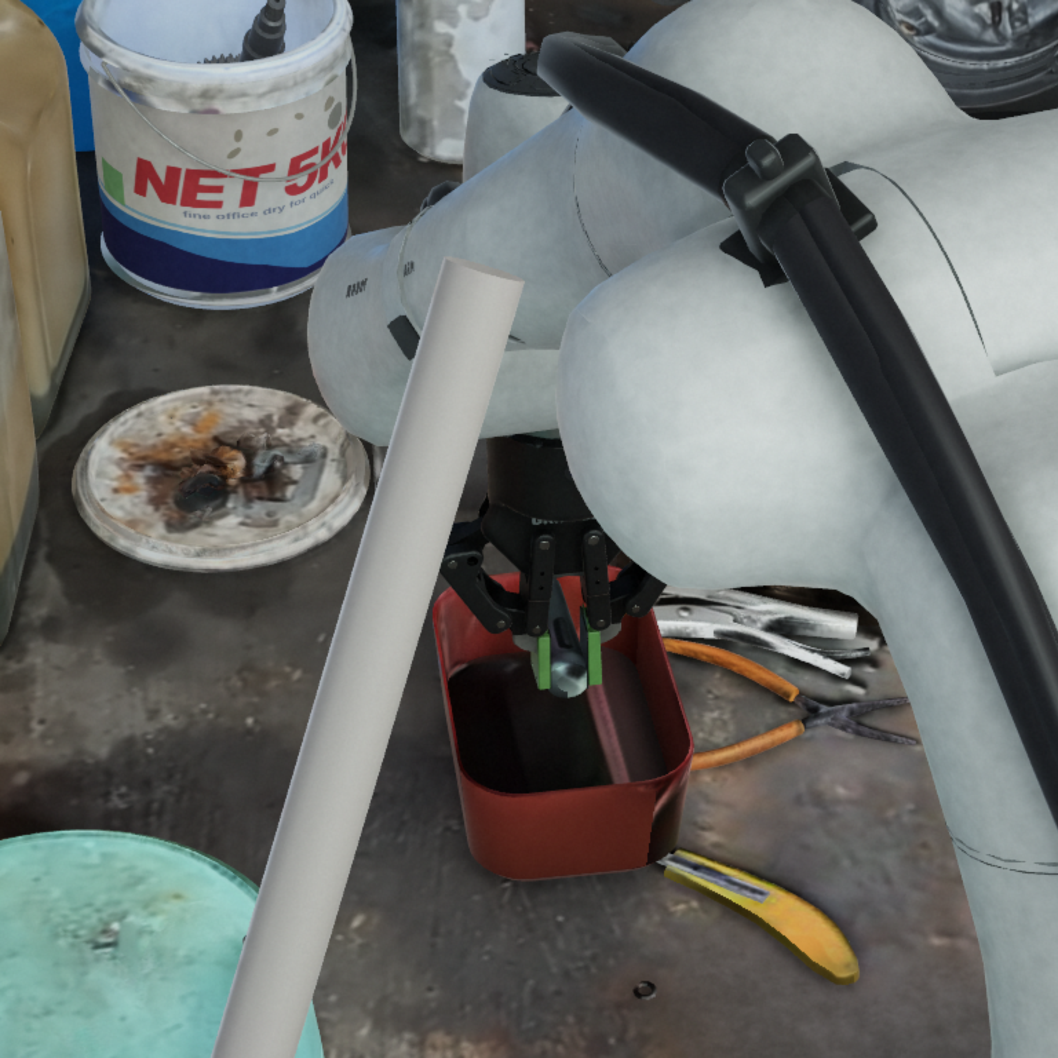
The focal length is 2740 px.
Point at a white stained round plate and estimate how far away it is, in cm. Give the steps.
Pixel: (237, 440)
Opposite edges: (71, 485), (370, 470)
Span in pixels = √((370 - 71)² + (485 - 470)²) = 299 px
Real span ≈ 18.8 cm
Depth = focal length · real span / span in pixels = 2740 · 18.8 / 299 = 172.3 cm
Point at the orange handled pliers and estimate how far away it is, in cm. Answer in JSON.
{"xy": [773, 681], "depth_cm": 159.9}
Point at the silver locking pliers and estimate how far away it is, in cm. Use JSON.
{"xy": [761, 627], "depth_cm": 164.6}
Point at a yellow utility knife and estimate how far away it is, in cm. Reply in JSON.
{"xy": [704, 872], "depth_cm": 147.4}
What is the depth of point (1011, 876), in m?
0.760
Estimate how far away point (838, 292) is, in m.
0.743
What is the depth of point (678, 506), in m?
0.773
